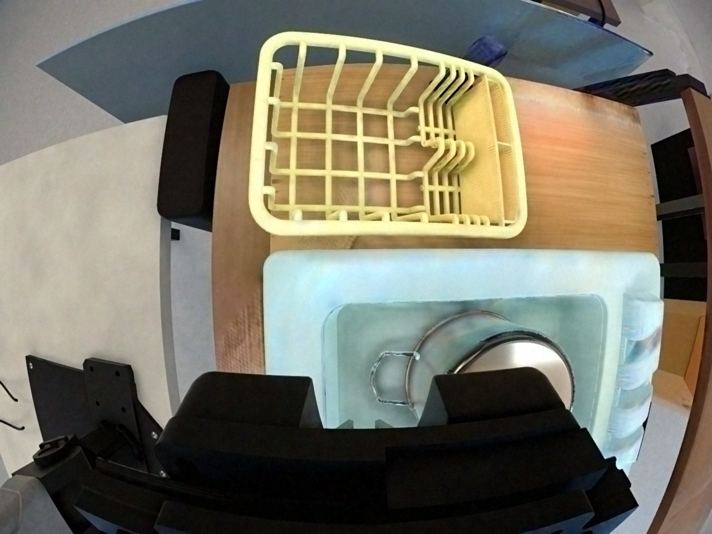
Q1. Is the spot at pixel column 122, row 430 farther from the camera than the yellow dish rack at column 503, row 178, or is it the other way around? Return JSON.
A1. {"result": "spot at pixel column 122, row 430"}

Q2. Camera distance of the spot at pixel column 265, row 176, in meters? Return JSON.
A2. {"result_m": 0.257}

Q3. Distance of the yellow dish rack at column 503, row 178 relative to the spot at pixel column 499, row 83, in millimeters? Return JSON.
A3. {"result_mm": 76}

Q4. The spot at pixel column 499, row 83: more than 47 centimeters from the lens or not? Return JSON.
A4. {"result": false}

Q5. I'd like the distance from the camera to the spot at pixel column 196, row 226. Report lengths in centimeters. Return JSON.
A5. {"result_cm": 31.4}

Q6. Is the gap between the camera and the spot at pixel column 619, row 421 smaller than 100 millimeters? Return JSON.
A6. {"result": false}

